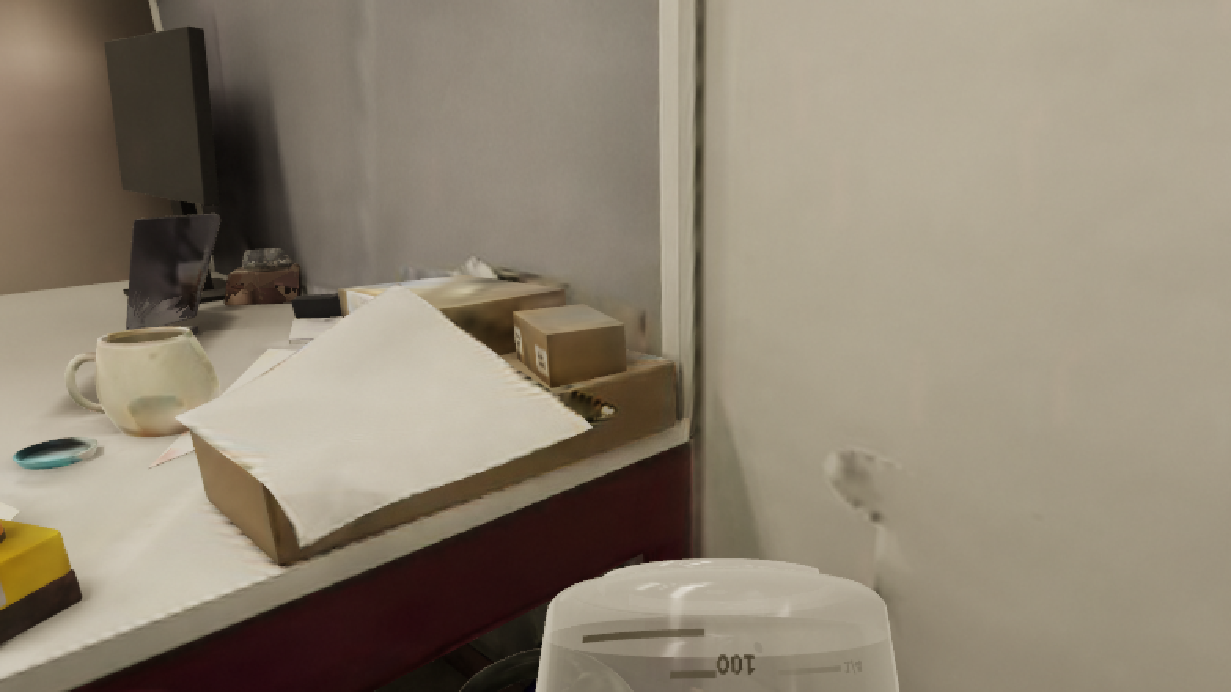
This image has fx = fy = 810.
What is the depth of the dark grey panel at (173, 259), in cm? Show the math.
True span ≈ 17.7 cm
Edge pixels: (169, 323), (176, 215)
Span in the image = sqrt((176 - 169)^2 + (323 - 215)^2) = 108 px
Depth = focal length * true span / span in the image = 810 * 17.7 / 108 = 132.8 cm
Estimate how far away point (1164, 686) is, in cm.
71.9
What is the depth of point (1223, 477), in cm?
64.0
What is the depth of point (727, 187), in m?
0.89
